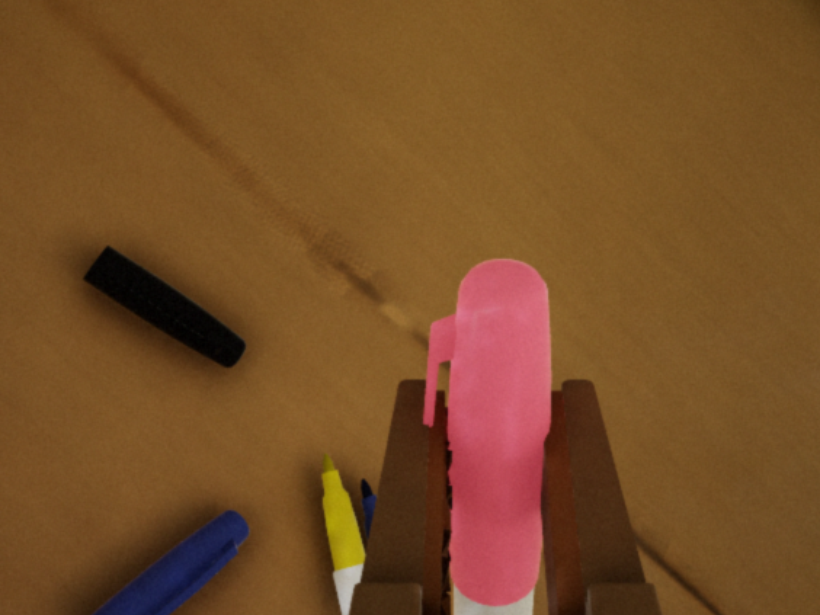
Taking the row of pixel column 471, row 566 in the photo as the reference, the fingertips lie above it.
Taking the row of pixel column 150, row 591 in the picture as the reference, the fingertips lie above it.
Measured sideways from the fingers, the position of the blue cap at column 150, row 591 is 0.092 m to the left.
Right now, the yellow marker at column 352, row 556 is 0.197 m from the gripper tips.
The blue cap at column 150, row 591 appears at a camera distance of 0.290 m.
